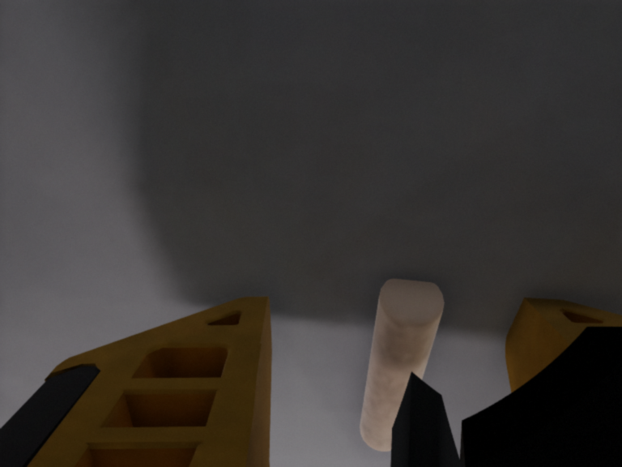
Input: How far is the point at x=193, y=157 from where the picture was taken?
Output: Somewhere near 8.6 cm.
Input: How far is the point at x=275, y=72 from where the picture was taken?
Output: Around 7.3 cm.
Input: Depth to the point at x=30, y=152, please.
Output: About 9.0 cm from the camera.
Input: The point at x=1, y=74 — depth?
Output: It's 7.9 cm away.
Input: Kindly provide the distance between the point at x=176, y=330 and the point at x=275, y=72.
Output: Approximately 3.9 cm.
